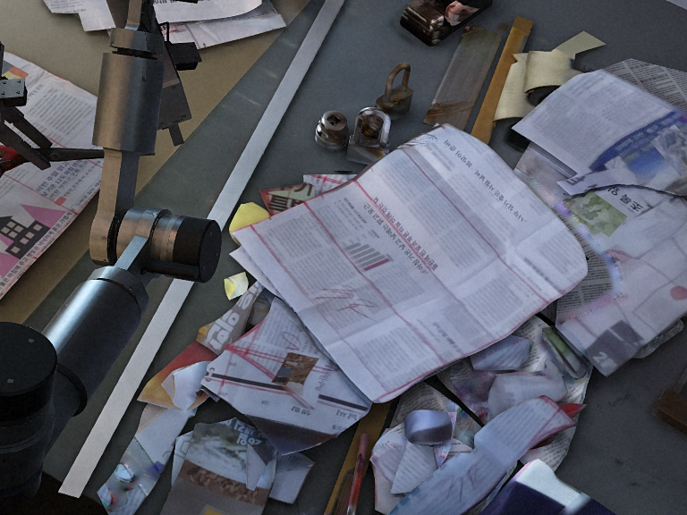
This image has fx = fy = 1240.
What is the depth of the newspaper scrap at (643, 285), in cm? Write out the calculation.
Actual size ≈ 11.9 cm
Opposite edges: (617, 253), (674, 323)
Apparent size = √((674 - 617)² + (323 - 253)²) = 90 px
Distance from the camera = focal length · actual size / apparent size = 1240 · 11.9 / 90 = 164.0 cm
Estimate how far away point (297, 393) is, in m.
1.373
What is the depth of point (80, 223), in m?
1.507
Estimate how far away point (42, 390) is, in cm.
88.1
